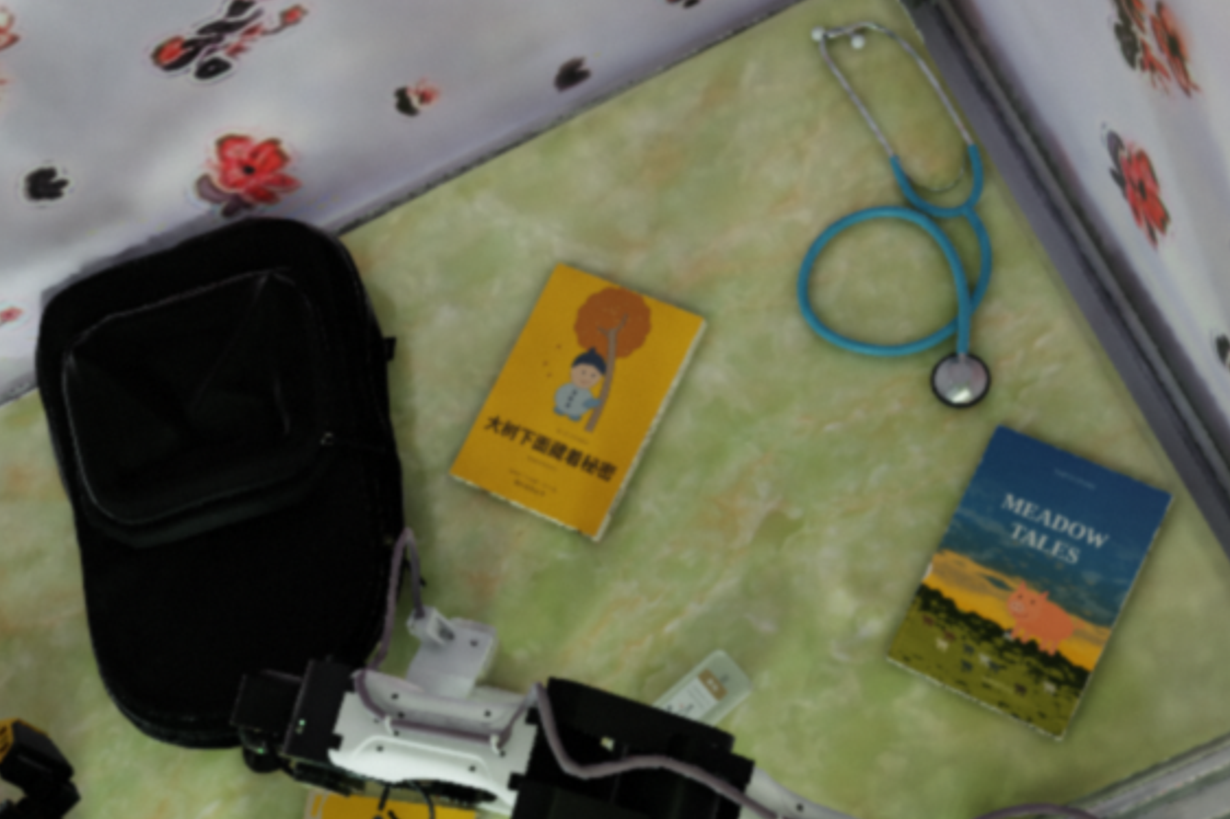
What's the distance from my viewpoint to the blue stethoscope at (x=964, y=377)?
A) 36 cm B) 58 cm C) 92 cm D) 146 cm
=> D) 146 cm
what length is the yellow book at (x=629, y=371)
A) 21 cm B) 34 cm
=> A) 21 cm
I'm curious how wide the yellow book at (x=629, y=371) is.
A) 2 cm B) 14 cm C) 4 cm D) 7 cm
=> B) 14 cm
